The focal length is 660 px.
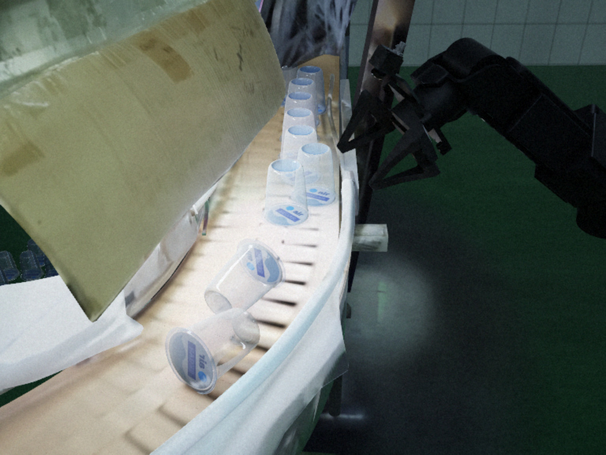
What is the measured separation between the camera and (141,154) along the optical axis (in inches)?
24.88

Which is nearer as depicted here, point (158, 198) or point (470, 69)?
point (158, 198)

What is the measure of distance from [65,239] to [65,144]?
0.274ft

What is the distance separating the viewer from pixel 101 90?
1.996ft

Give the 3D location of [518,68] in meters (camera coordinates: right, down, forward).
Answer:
(0.256, -0.190, 0.789)

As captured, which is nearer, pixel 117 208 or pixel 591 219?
pixel 117 208

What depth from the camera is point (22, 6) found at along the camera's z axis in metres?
0.57

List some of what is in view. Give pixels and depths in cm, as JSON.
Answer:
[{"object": "clear water cup", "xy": [233, 287], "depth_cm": 75.2}, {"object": "curved guide rail", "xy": [282, 344], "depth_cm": 65.9}]

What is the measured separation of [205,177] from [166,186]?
0.240 ft

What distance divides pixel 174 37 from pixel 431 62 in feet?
0.99

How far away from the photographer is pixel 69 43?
2.017 feet

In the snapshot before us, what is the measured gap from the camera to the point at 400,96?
79.3cm

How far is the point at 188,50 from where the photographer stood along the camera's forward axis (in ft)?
2.51

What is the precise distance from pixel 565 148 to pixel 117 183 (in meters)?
0.56

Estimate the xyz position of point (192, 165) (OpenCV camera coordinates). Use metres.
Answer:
(-0.117, -0.066, 0.705)

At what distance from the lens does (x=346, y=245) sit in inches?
32.42

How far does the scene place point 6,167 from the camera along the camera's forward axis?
0.49 m

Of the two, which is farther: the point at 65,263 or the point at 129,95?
the point at 129,95
